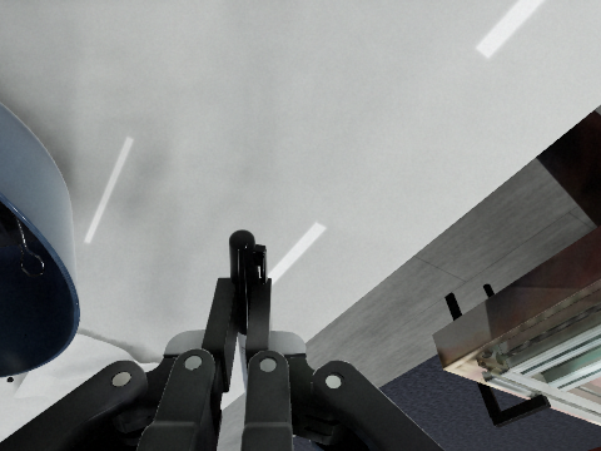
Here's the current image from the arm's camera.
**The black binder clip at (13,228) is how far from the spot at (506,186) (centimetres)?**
Roughly 137.6cm.

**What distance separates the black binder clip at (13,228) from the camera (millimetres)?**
Roughly 186mm.

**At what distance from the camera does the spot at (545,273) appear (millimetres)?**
Roughly 498mm.

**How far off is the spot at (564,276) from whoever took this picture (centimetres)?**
Roughly 47.7cm.

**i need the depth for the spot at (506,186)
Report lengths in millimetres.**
Roughly 1290mm.

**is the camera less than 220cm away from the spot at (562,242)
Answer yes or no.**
Yes.

